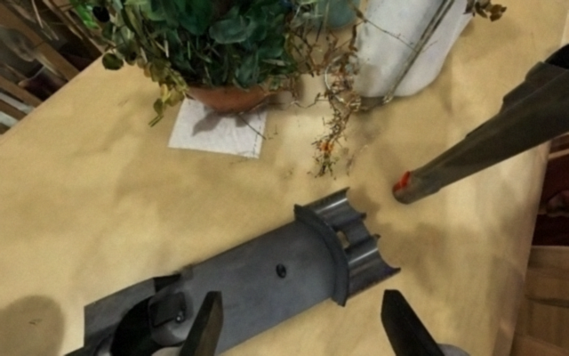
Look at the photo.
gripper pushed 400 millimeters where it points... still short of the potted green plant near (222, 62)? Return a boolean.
false

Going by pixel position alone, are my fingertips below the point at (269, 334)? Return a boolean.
false

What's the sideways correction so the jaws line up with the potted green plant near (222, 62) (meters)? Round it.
0.09 meters to the left

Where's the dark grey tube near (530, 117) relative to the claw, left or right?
right

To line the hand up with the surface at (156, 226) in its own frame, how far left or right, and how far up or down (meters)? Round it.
0.18 meters to the left; 0.04 meters down

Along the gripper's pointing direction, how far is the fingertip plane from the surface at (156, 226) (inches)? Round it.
roughly 6 inches

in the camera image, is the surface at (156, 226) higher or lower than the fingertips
higher

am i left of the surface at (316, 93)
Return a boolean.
true

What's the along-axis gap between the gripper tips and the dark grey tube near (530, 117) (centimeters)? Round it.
roughly 3 centimeters

